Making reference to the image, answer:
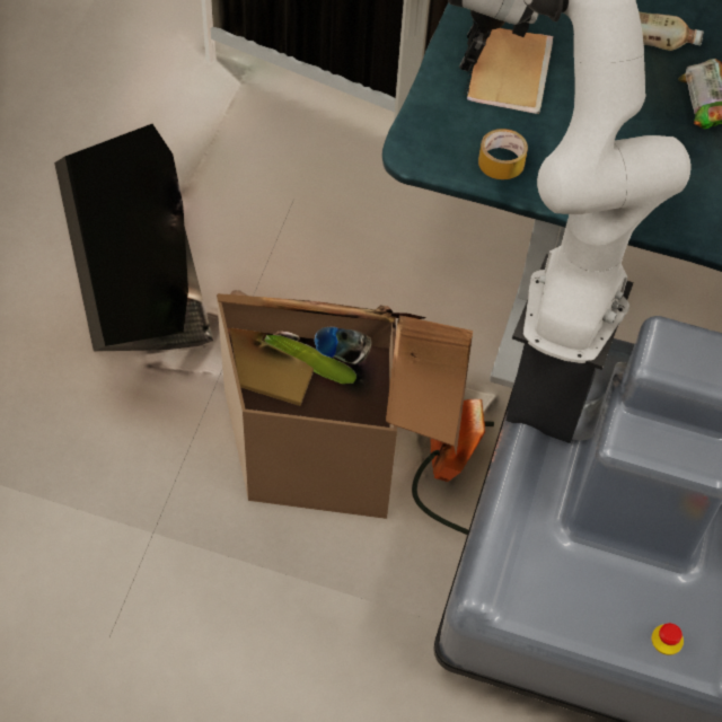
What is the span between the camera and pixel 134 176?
3.581 meters

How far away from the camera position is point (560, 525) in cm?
275.2

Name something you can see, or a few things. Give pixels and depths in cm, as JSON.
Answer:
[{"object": "black rectangular box", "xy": [155, 289], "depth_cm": 338.8}, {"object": "flat yellow-tan square", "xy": [278, 372], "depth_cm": 298.5}, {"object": "beige drink bottle", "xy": [665, 37], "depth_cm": 290.0}, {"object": "yellow tape roll", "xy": [489, 163], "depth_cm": 269.6}, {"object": "open cardboard box", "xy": [327, 468], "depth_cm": 297.2}]

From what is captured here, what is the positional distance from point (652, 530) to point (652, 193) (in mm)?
701

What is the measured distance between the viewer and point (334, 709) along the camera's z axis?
2887 mm

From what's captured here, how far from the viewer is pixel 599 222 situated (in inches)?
92.81

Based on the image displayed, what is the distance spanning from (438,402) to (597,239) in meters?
0.614

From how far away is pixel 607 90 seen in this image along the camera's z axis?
7.186 feet

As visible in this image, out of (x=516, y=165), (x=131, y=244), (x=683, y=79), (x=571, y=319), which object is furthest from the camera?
(x=131, y=244)

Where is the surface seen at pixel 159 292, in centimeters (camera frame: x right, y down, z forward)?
(-48.9, -16.6, 338.3)

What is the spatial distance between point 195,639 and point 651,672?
96.3 cm

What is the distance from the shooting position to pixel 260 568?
3055mm

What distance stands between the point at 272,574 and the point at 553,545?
25.99 inches

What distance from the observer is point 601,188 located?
7.346 feet

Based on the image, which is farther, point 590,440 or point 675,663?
point 590,440

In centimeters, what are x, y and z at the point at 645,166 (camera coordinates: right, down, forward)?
(46.0, -31.4, 224.6)

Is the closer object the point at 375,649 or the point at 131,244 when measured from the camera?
the point at 375,649

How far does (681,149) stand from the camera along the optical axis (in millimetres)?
2269
